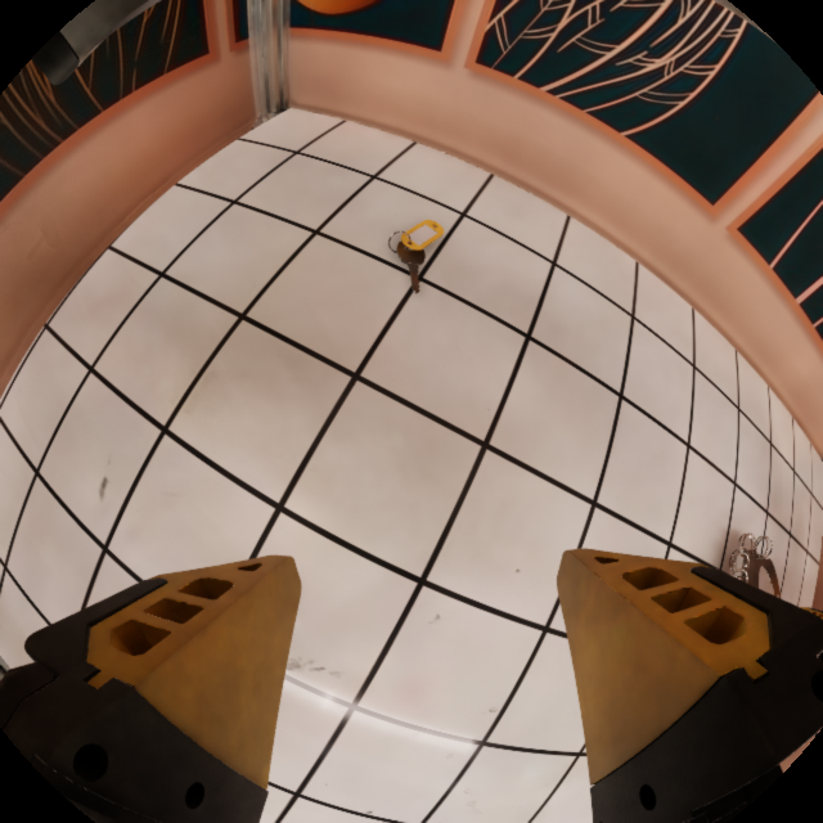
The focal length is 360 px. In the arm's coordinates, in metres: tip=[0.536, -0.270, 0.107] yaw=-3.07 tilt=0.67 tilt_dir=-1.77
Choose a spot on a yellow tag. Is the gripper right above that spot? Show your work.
Yellow tag: pixel (419, 232)
Going straight down, the gripper lands at: (384, 543)
Gap right in the image ≈ 0.027 m
Gap up in the image ≈ 0.247 m
Image right, in the arm's axes = (cos(yaw), sin(yaw)) = (cos(-3.07), sin(-3.07)) = (-0.997, -0.072)
Image up, in the arm's axes = (-sin(yaw), cos(yaw)) = (0.072, -0.997)
Move = gap right × image right + gap up × image up = 0.027 × (-0.997, -0.072) + 0.247 × (0.072, -0.997) = (-0.009, -0.248) m
Goal = tip + move = (0.536, -0.270) + (-0.009, -0.248) = (0.527, -0.518) m
Length of the move = √((-0.009)² + (-0.248)²) = 0.248 m
Lined up (within 0.02 m)? 0.248 ≥ 0.02, so no
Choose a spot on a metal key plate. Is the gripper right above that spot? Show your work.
Metal key plate: pixel (754, 570)
Going straight down, the gripper lands at: (384, 543)
Gap right in the image ≈ 0.347 m
Gap up in the image ≈ -0.075 m
Image right, in the arm's axes = (cos(yaw), sin(yaw)) = (cos(-3.07), sin(-3.07)) = (-0.997, -0.072)
Image up, in the arm's axes = (-sin(yaw), cos(yaw)) = (0.072, -0.997)
Move = gap right × image right + gap up × image up = 0.347 × (-0.997, -0.072) + (-0.075) × (0.072, -0.997) = (-0.351, 0.050) m
Goal = tip + move = (0.536, -0.270) + (-0.351, 0.050) = (0.185, -0.220) m
Length of the move = √((-0.351)² + 0.050²) = 0.355 m
Lined up (within 0.02 m)? 0.355 ≥ 0.02, so no
